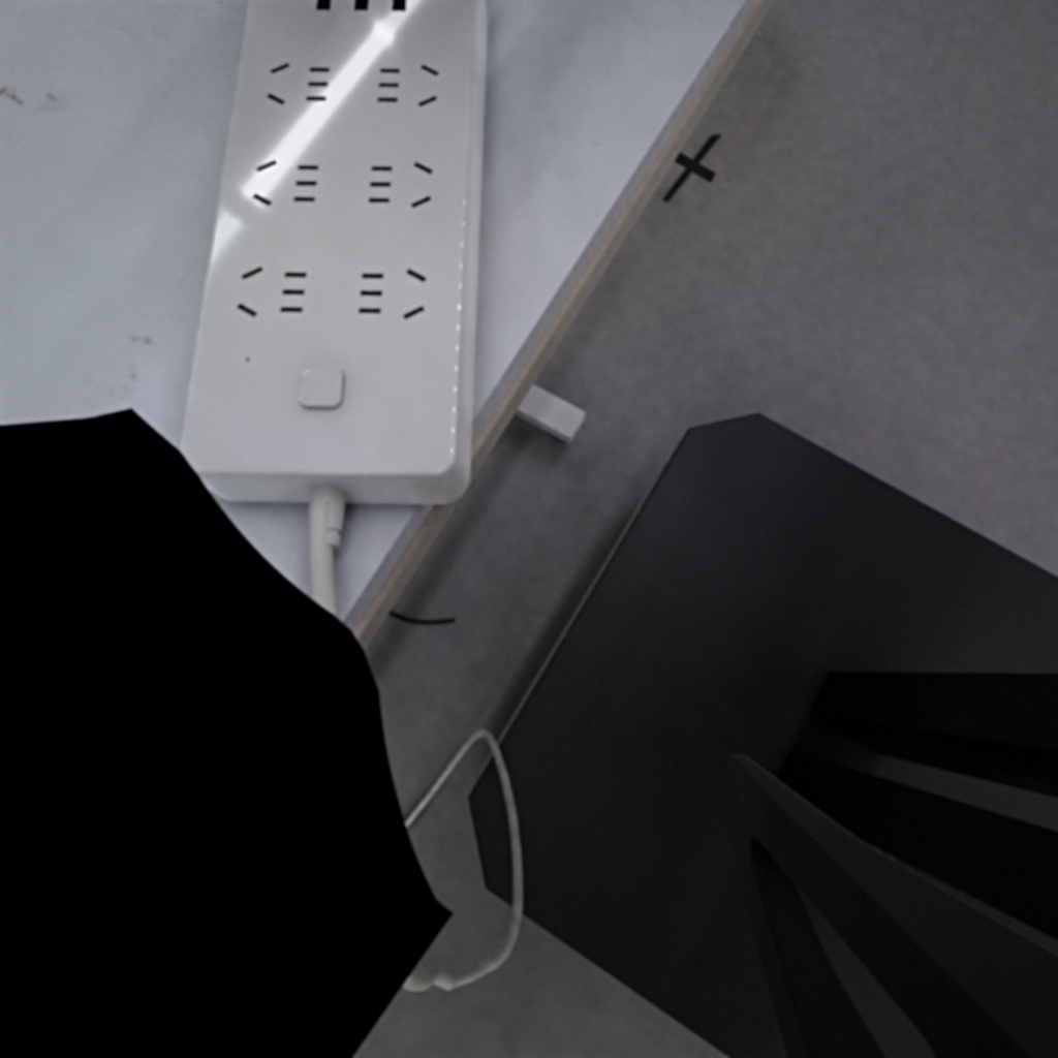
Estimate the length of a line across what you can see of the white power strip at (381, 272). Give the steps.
Real size ≈ 8.8 cm
Opposite edges: (206, 266), (477, 276)
Apparent size = sqrt((477 - 206)^2 + (276 - 266)^2) = 271 px
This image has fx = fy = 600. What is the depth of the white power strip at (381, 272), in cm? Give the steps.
Depth = focal length * real size / apparent size = 600 * 8.8 / 271 = 19.5 cm
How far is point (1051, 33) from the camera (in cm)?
117.1
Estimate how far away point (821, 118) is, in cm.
112.4
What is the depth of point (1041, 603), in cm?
66.6
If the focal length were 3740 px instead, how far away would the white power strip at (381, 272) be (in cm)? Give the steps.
Depth = focal length * real size / apparent size = 3740 * 8.8 / 271 = 121.4 cm
